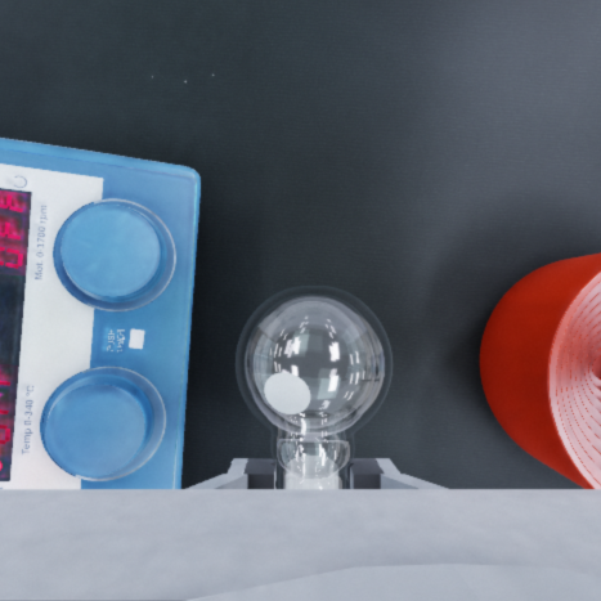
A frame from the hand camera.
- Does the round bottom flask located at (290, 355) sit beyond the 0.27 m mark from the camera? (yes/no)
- No
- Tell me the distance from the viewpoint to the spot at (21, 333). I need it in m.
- 0.140 m
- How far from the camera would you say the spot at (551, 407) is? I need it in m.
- 0.134 m
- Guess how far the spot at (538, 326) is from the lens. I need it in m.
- 0.146 m
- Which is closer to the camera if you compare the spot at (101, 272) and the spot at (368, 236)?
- The spot at (101, 272)
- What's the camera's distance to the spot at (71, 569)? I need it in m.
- 0.059 m
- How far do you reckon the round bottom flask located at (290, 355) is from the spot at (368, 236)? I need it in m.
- 0.097 m
